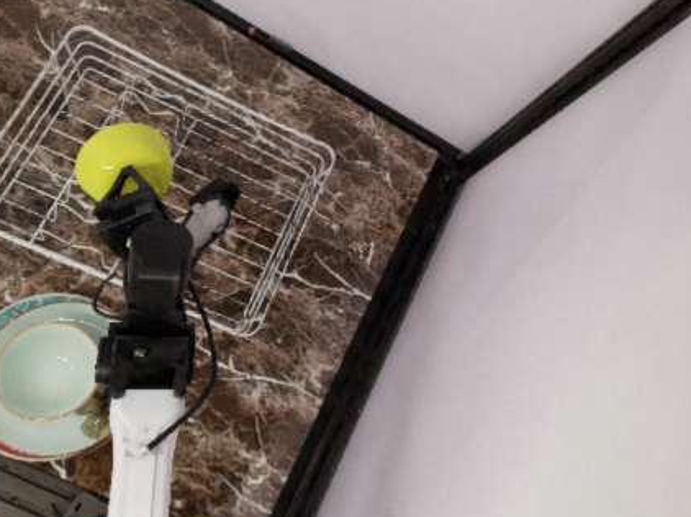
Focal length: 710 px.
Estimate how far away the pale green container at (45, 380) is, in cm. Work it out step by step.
Physical span ~ 12.0 cm
Endpoints: (45, 322), (45, 420)
Apparent span = 420 - 322 = 98 px
Distance = focal length * physical span / apparent span = 710 * 12.0 / 98 = 86.9 cm
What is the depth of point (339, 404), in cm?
111.2
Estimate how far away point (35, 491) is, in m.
0.91
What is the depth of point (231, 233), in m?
1.06
